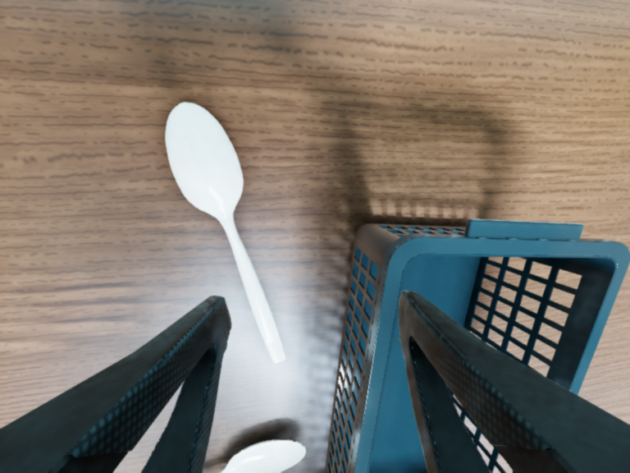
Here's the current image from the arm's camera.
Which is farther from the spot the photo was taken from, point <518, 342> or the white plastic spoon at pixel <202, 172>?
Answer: point <518, 342>
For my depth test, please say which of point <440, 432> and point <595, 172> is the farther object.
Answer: point <595, 172>
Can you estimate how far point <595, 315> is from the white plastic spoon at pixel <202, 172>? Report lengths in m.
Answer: 0.216 m
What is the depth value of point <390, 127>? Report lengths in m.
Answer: 0.185 m
